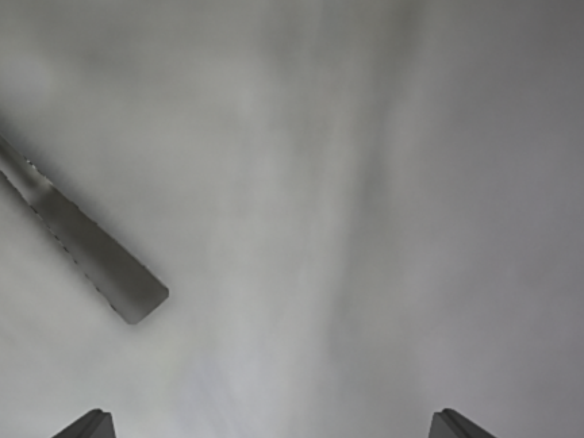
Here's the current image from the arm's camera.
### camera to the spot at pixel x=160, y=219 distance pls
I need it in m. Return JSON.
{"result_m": 0.341}

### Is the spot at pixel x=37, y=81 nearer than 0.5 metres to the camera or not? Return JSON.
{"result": true}

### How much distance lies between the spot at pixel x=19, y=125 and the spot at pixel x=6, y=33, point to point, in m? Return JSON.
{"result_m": 0.035}

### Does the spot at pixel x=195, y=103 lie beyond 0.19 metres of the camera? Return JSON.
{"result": true}

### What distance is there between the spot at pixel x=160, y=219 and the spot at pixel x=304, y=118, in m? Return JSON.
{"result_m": 0.071}

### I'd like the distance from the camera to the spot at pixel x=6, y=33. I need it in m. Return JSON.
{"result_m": 0.310}

